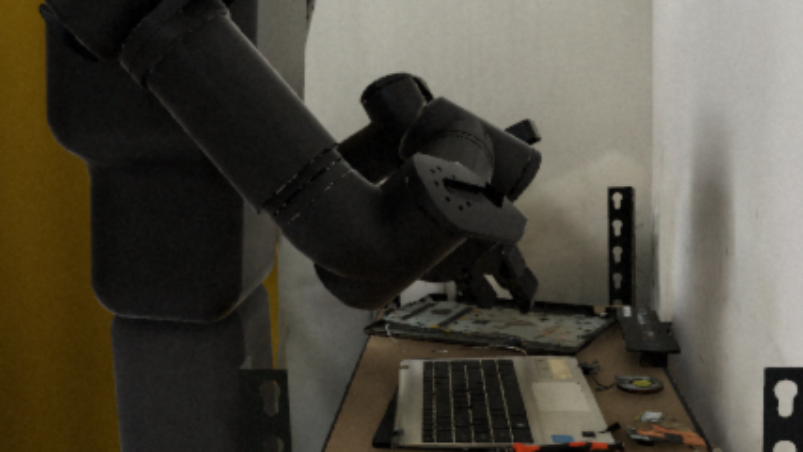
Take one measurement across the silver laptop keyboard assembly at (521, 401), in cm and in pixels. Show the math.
Actual size ~ 20.1 cm
Endpoints: (396, 403), (595, 400)
Size in pixels = sqrt((595 - 396)**2 + (403 - 400)**2) = 199 px
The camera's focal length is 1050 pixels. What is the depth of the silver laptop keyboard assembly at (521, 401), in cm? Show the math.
Depth = focal length * actual size / size in pixels = 1050 * 20.1 / 199 = 106.1 cm
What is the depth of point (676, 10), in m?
1.262
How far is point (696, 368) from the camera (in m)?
1.144
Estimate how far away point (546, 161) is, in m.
1.530
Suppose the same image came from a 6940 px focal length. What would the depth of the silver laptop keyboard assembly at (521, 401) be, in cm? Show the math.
Depth = focal length * actual size / size in pixels = 6940 * 20.1 / 199 = 701.0 cm
